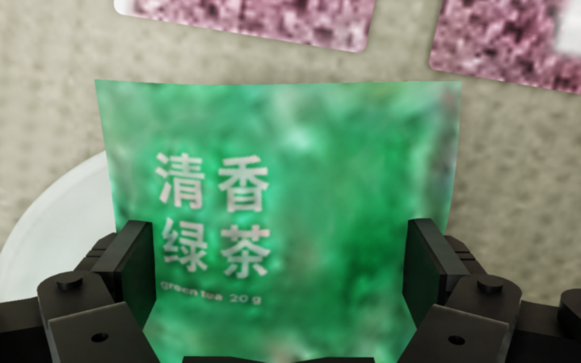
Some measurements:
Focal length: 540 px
**Range to pixel [8, 350] in mm?**
~101 mm.

**Check which of pixel [421, 290] and pixel [314, 75] is farther from the camera.**
Pixel [314, 75].

**Who's farther from the camera here, pixel [389, 110] or pixel [534, 110]?**
Pixel [534, 110].

**Could you check if pixel [400, 77] is closer to the camera than 400 mm?**
Yes.

**Pixel [110, 67] is how far from the camera in mm?**
~192 mm.

